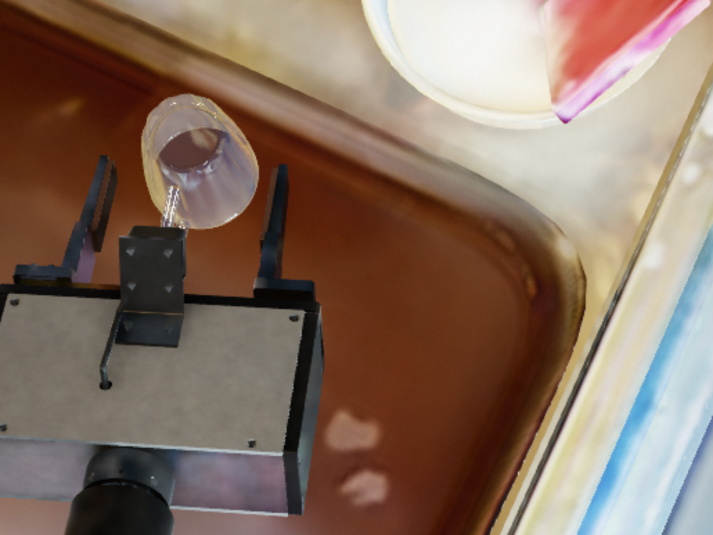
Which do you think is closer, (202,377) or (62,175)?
(202,377)

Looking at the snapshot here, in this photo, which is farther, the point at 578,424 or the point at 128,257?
the point at 578,424

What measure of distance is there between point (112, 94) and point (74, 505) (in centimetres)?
26.5

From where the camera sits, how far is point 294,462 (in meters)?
0.920

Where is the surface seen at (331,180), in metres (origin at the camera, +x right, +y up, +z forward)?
(-0.012, 0.042, 1.086)

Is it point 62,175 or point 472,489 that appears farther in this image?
point 62,175

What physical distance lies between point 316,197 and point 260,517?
0.157m

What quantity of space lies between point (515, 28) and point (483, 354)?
157mm

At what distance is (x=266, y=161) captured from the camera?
1.092 metres

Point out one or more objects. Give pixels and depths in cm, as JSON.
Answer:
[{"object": "clear glass cup", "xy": [188, 137], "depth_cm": 103.5}]

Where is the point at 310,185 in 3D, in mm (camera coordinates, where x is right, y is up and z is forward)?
(-22, 40, 1086)

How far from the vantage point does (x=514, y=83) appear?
3.504 feet

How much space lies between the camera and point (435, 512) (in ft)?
3.396

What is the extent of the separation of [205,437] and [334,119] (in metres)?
0.214

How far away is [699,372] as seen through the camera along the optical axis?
1.039 m

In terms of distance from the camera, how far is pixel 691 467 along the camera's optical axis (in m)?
1.031

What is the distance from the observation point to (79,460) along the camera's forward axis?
36.80 inches

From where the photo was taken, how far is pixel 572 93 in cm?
100.4
